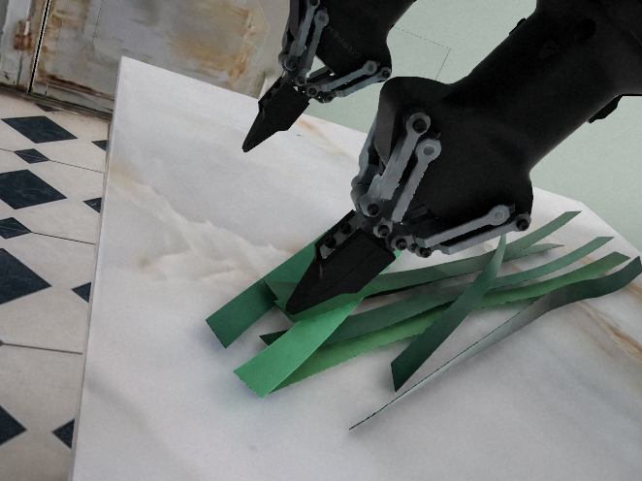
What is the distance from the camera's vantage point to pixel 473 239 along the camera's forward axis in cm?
29.5

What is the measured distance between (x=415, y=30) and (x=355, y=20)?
1372 mm

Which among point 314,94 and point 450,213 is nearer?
point 450,213

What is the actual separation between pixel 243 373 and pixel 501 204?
0.134 meters

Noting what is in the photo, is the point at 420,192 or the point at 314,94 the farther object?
the point at 314,94

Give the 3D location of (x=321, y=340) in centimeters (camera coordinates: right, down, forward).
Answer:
(0.0, 5.0, 32.2)

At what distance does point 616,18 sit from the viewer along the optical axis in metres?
0.232

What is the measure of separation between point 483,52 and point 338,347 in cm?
166.6

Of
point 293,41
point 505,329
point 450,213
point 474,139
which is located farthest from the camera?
point 293,41

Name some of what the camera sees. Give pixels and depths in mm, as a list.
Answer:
- long green strip (289, 353): 299 mm

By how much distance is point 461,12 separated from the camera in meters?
1.746

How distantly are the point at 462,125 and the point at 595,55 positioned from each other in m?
0.056

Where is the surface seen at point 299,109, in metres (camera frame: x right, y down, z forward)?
(-0.016, -0.097, 0.476)

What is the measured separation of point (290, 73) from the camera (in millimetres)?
467

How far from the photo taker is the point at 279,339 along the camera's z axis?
30.4 centimetres

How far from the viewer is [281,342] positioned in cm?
30.3

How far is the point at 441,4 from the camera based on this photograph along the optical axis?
1.722m

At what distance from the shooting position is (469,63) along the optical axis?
183.4cm
